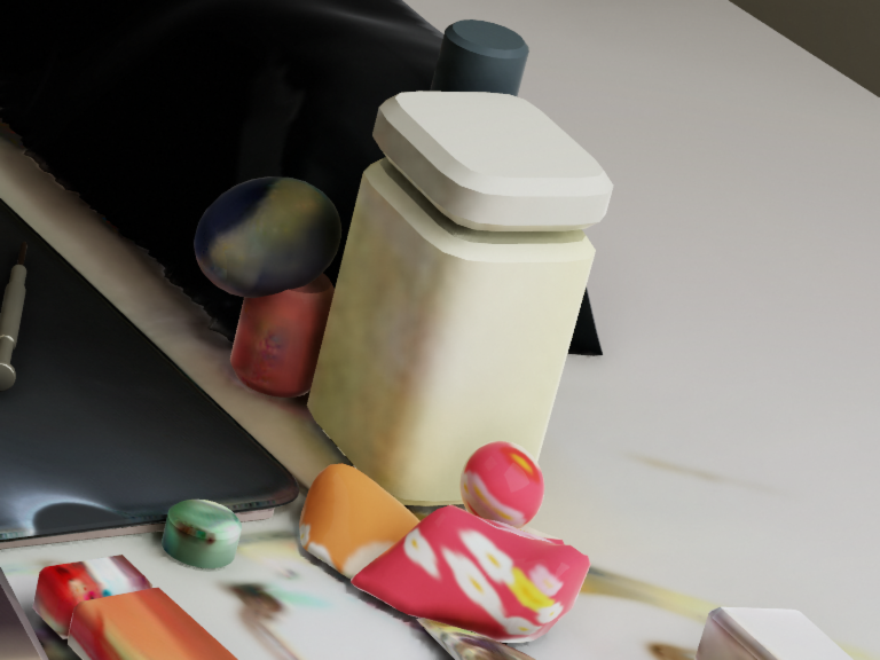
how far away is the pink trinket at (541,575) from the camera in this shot 29.1 in
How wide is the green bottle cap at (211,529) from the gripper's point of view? 0.6 in
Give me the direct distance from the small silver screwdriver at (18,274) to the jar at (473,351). 4.8 in
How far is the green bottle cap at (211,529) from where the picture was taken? 29.4 in
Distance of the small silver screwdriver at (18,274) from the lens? 32.7 in
